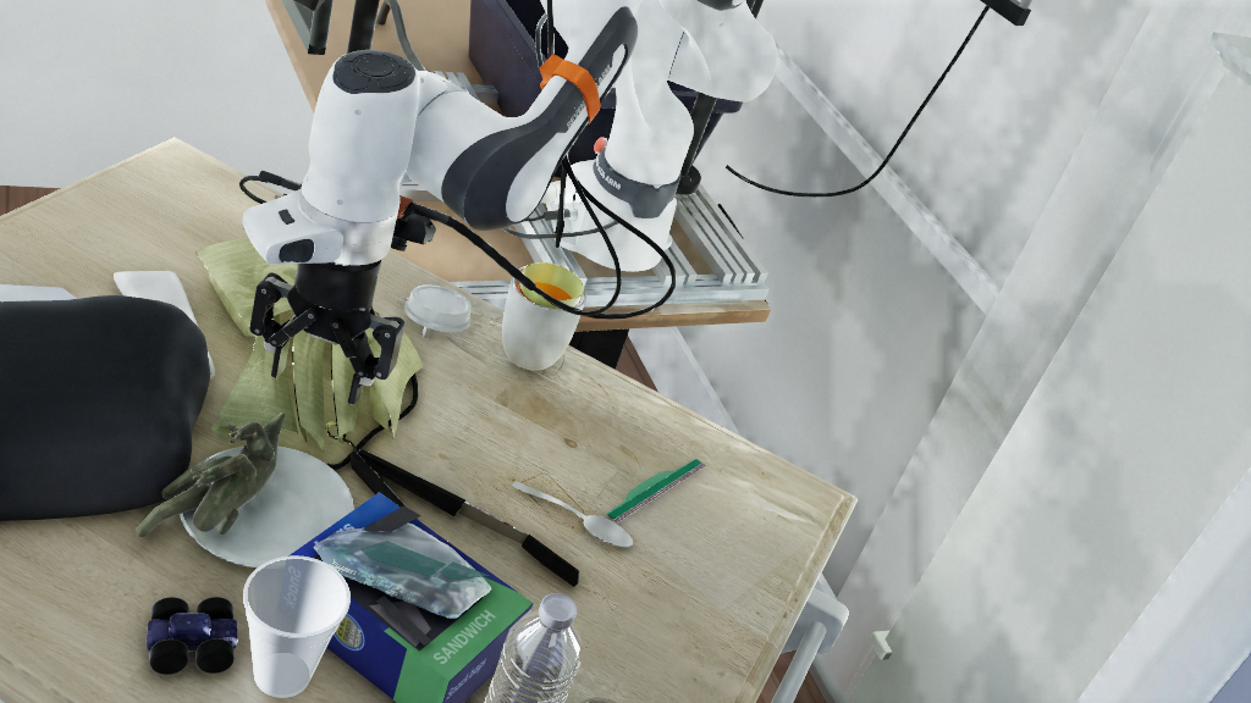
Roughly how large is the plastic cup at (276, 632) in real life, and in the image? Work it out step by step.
True size ~ 11.5 cm
Edge pixels: (254, 675), (317, 559)
Apparent size = sqrt((317 - 254)**2 + (675 - 559)**2) = 132 px
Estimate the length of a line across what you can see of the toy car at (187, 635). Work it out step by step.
True size ~ 7.5 cm
Edge pixels: (146, 635), (236, 635)
Apparent size = 236 - 146 = 90 px
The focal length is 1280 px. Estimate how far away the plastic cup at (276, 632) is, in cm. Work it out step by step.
Distance = focal length * true size / apparent size = 1280 * 11.5 / 132 = 111.5 cm
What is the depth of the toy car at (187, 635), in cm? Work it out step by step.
Distance = focal length * true size / apparent size = 1280 * 7.5 / 90 = 106.7 cm
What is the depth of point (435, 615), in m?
1.153
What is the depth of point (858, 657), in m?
2.446
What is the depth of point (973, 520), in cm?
134.9
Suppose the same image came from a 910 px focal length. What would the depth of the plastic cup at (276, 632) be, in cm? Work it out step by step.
Distance = focal length * true size / apparent size = 910 * 11.5 / 132 = 79.3 cm
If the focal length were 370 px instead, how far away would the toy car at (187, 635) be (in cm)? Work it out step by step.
Distance = focal length * true size / apparent size = 370 * 7.5 / 90 = 30.8 cm
